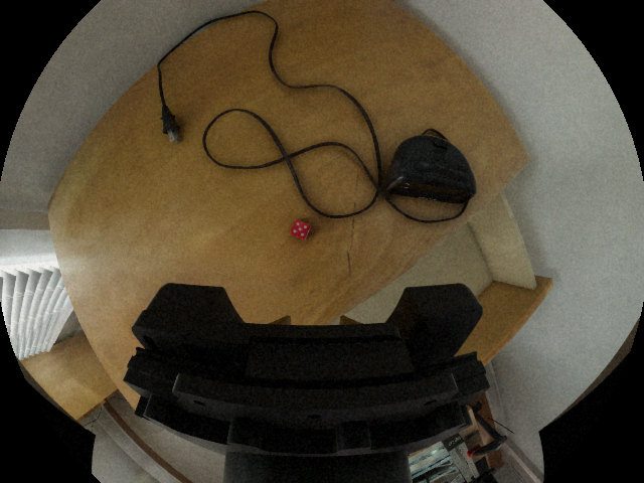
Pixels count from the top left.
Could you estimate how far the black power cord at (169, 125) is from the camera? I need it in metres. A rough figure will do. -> 0.20 metres
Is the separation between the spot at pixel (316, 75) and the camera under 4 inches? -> no
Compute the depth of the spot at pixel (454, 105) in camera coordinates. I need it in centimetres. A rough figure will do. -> 23 centimetres
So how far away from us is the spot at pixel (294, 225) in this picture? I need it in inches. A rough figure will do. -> 8 inches
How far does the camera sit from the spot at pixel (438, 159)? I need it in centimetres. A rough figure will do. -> 19 centimetres
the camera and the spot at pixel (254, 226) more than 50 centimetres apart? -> no
